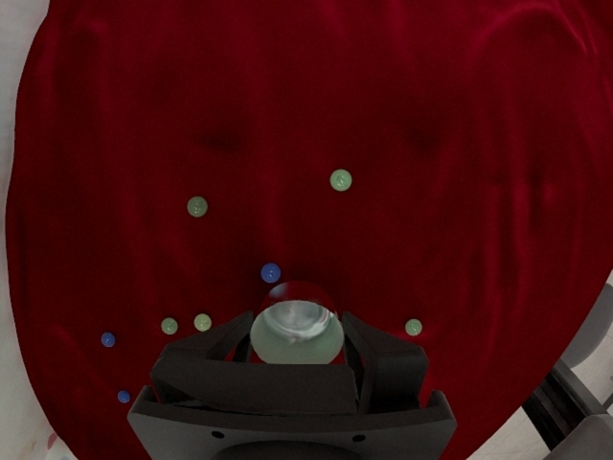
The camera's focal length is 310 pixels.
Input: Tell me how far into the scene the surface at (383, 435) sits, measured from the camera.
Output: around 0.071 metres
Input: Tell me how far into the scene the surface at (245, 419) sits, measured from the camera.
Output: around 0.074 metres
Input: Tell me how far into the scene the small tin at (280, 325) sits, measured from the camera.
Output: around 0.195 metres
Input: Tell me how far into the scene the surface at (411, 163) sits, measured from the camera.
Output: around 0.192 metres
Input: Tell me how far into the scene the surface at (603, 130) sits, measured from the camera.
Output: around 0.178 metres
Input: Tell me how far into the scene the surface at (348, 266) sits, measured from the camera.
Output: around 0.215 metres
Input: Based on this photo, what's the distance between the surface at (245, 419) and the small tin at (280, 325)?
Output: around 0.122 metres
